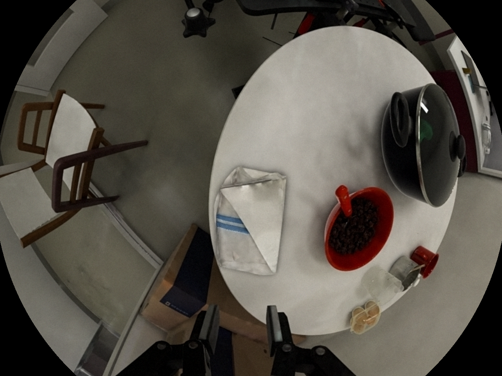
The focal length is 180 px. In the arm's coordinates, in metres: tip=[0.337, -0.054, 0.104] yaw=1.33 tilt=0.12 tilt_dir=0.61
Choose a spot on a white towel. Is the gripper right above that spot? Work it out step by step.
White towel: at (258, 245)
Where the gripper would land: (237, 226)
Gap right in the image ≈ 0.035 m
Gap up in the image ≈ -0.036 m
Image right, in the arm's axes = (cos(yaw), sin(yaw)) = (cos(1.33), sin(1.33)) = (0.238, 0.971)
Image up, in the arm's axes = (-sin(yaw), cos(yaw)) = (-0.971, 0.238)
Move = gap right · image right + gap up · image up = 0.035 · (0.238, 0.971) + (-0.036) · (-0.971, 0.238) = (0.043, 0.025) m
Goal = tip + move = (0.337, -0.054) + (0.043, 0.025) = (0.380, -0.029) m
Distance to move = √(0.043² + 0.025²) = 0.050 m
Lined up (within 0.02 m)? 0.050 ≥ 0.02, so no
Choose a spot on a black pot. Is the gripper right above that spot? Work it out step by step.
Black pot: at (400, 135)
Where the gripper would land: (237, 226)
Gap right in the image ≈ 0.218 m
Gap up in the image ≈ 0.153 m
Image right, in the arm's axes = (cos(yaw), sin(yaw)) = (cos(1.33), sin(1.33)) = (0.238, 0.971)
Image up, in the arm's axes = (-sin(yaw), cos(yaw)) = (-0.971, 0.238)
Move = gap right · image right + gap up · image up = 0.218 · (0.238, 0.971) + 0.153 · (-0.971, 0.238) = (-0.097, 0.248) m
Goal = tip + move = (0.337, -0.054) + (-0.097, 0.248) = (0.240, 0.194) m
Distance to move = √((-0.097)² + 0.248²) = 0.266 m
Lined up (within 0.02 m)? 0.266 ≥ 0.02, so no
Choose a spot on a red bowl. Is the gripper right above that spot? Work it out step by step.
Red bowl: at (384, 206)
Where the gripper would land: (237, 226)
Gap right in the image ≈ 0.275 m
Gap up in the image ≈ 0.029 m
Image right, in the arm's axes = (cos(yaw), sin(yaw)) = (cos(1.33), sin(1.33)) = (0.238, 0.971)
Image up, in the arm's axes = (-sin(yaw), cos(yaw)) = (-0.971, 0.238)
Move = gap right · image right + gap up · image up = 0.275 · (0.238, 0.971) + 0.029 · (-0.971, 0.238) = (0.037, 0.274) m
Goal = tip + move = (0.337, -0.054) + (0.037, 0.274) = (0.374, 0.220) m
Distance to move = √(0.037² + 0.274²) = 0.276 m
Lined up (within 0.02 m)? 0.276 ≥ 0.02, so no
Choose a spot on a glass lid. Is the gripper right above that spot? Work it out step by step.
Glass lid: at (435, 167)
Where the gripper would land: (237, 226)
Gap right in the image ≈ 0.318 m
Gap up in the image ≈ 0.116 m
Image right, in the arm's axes = (cos(yaw), sin(yaw)) = (cos(1.33), sin(1.33)) = (0.238, 0.971)
Image up, in the arm's axes = (-sin(yaw), cos(yaw)) = (-0.971, 0.238)
Move = gap right · image right + gap up · image up = 0.318 · (0.238, 0.971) + 0.116 · (-0.971, 0.238) = (-0.037, 0.336) m
Goal = tip + move = (0.337, -0.054) + (-0.037, 0.336) = (0.300, 0.282) m
Distance to move = √((-0.037)² + 0.336²) = 0.338 m
Lined up (within 0.02 m)? 0.338 ≥ 0.02, so no
